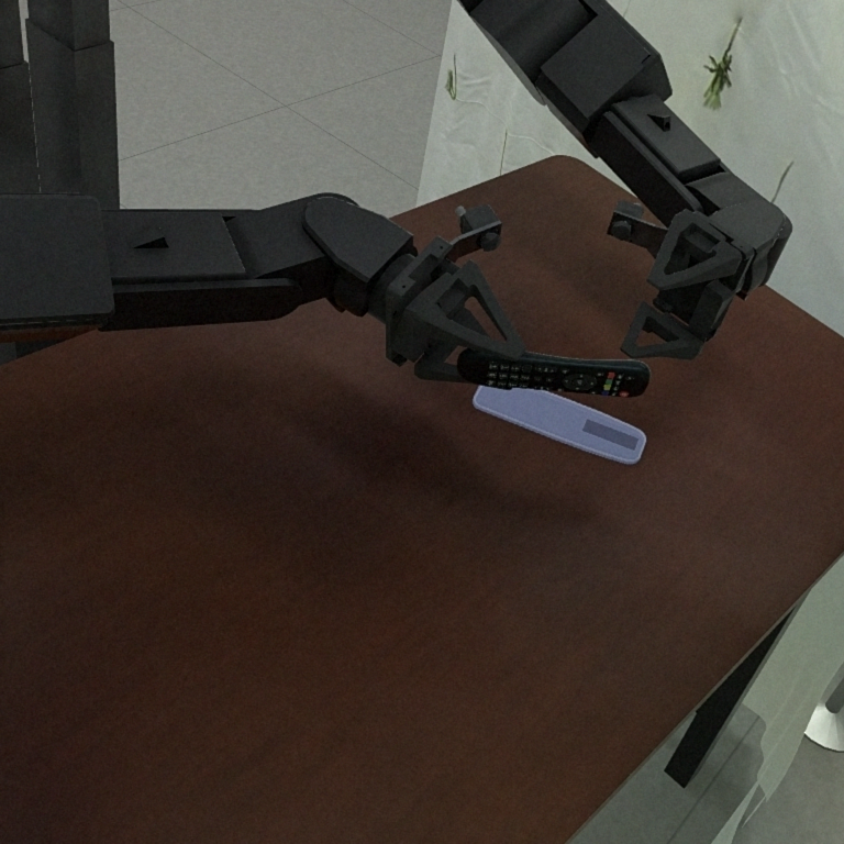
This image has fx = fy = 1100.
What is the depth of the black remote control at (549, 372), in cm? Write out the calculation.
True size ≈ 14.6 cm
Endpoints: (456, 365), (649, 380)
Size in pixels = sqrt((649 - 456)^2 + (380 - 365)^2) = 194 px
Depth = focal length * true size / size in pixels = 1100 * 14.6 / 194 = 82.8 cm
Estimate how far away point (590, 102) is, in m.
1.045
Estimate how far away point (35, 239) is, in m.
0.688
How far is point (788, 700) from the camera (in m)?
1.600
